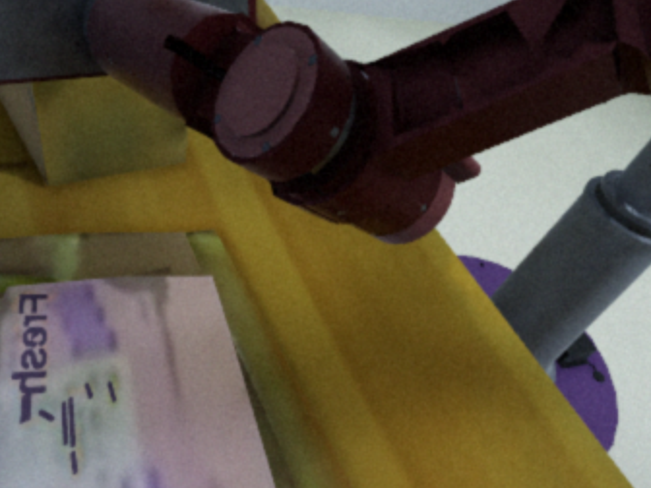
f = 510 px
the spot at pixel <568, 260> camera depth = 80 centimeters.
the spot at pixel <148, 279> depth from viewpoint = 33 centimeters.
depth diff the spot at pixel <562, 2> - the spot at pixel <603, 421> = -85 centimeters.
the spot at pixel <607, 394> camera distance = 106 centimeters.
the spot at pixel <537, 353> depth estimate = 91 centimeters.
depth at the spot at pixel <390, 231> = 23 centimeters.
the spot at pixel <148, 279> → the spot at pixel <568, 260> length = 69 centimeters.
